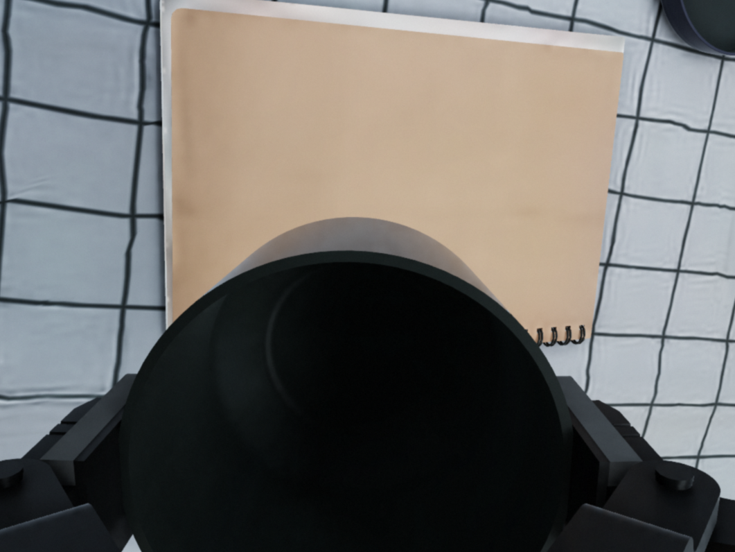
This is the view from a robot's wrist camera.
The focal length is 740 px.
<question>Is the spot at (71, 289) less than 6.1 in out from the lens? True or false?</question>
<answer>false</answer>
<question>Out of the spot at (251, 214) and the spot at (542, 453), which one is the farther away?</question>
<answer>That would be the spot at (251, 214).</answer>
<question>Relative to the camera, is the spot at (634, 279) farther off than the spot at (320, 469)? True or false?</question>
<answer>true</answer>
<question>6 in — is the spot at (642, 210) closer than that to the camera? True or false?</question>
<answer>false</answer>
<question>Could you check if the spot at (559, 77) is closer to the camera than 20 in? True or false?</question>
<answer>true</answer>
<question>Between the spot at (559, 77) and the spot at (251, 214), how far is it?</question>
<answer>About 6.1 in apart.</answer>
